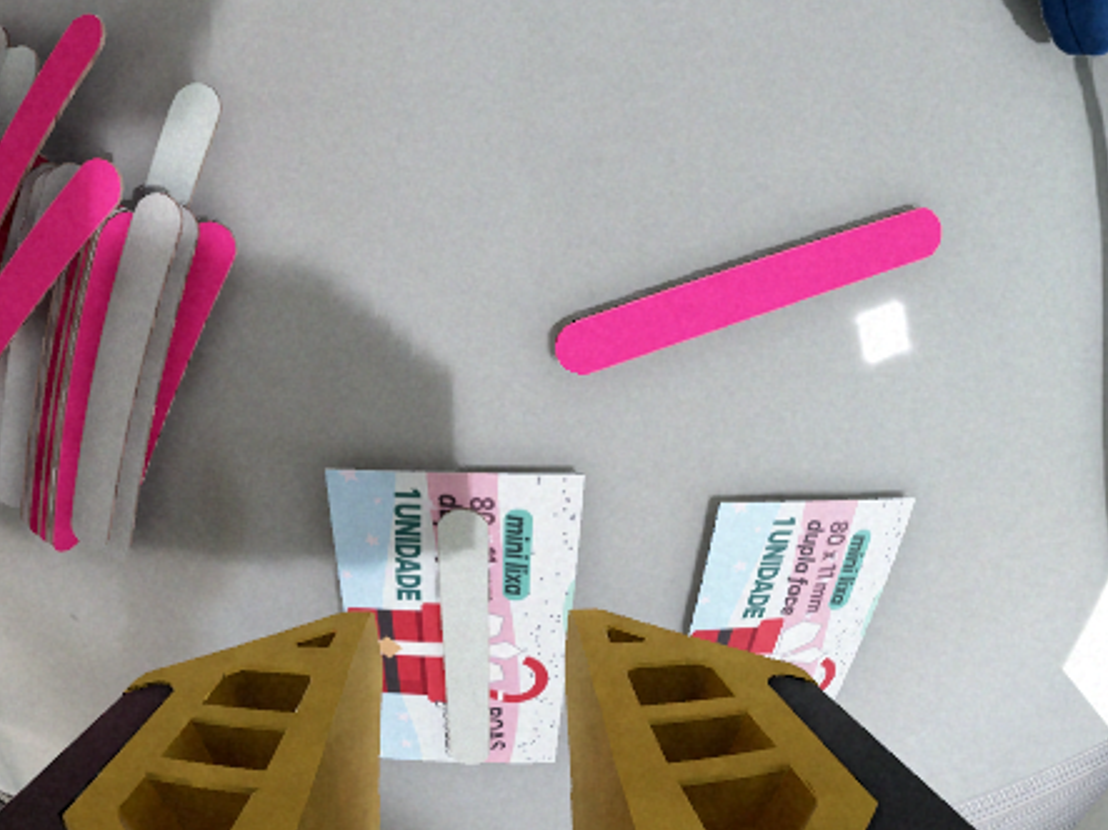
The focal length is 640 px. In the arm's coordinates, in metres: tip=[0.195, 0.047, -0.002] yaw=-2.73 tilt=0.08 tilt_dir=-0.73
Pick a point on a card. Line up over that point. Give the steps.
Card: pixel (518, 581)
Spot straight below the gripper: (478, 519)
Error right in the image ≈ 0.009 m
Error up in the image ≈ -0.017 m
Image right, in the arm's axes = (cos(yaw), sin(yaw)) = (cos(-2.73), sin(-2.73)) = (-0.916, -0.400)
Image up, in the arm's axes = (-sin(yaw), cos(yaw)) = (0.400, -0.916)
Move = error right · image right + error up · image up = 0.009 · (-0.916, -0.400) + (-0.017) · (0.400, -0.916) = (-0.015, 0.012) m
Goal = tip + move = (0.195, 0.047) + (-0.015, 0.012) = (0.180, 0.059) m
Length of the move = √((-0.015)² + 0.012²) = 0.019 m
Lined up before the move (within 0.02 m)? 0.019 < 0.02, so yes
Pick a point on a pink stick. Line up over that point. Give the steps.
Pink stick: pixel (684, 303)
Spot straight below the gripper: (478, 519)
Error right in the image ≈ 0.037 m
Error up in the image ≈ 0.042 m
Image right, in the arm's axes = (cos(yaw), sin(yaw)) = (cos(-2.73), sin(-2.73)) = (-0.916, -0.400)
Image up, in the arm's axes = (-sin(yaw), cos(yaw)) = (0.400, -0.916)
Move = error right · image right + error up · image up = 0.037 · (-0.916, -0.400) + 0.042 · (0.400, -0.916) = (-0.017, -0.053) m
Goal = tip + move = (0.195, 0.047) + (-0.017, -0.053) = (0.178, -0.006) m
Length of the move = √((-0.017)² + (-0.053)²) = 0.056 m
Lined up before the move (within 0.02 m)? 0.056 ≥ 0.02, so no
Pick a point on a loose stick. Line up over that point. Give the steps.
Loose stick: pixel (98, 508)
Spot straight below the gripper: (478, 519)
Error right in the image ≈ -0.081 m
Error up in the image ≈ 0.002 m
Image right, in the arm's axes = (cos(yaw), sin(yaw)) = (cos(-2.73), sin(-2.73)) = (-0.916, -0.400)
Image up, in the arm's axes = (-sin(yaw), cos(yaw)) = (0.400, -0.916)
Move = error right · image right + error up · image up = -0.081 · (-0.916, -0.400) + 0.002 · (0.400, -0.916) = (0.075, 0.031) m
Goal = tip + move = (0.195, 0.047) + (0.075, 0.031) = (0.270, 0.078) m
Length of the move = √(0.075² + 0.031²) = 0.081 m
Lined up before the move (within 0.02 m)? 0.081 ≥ 0.02, so no
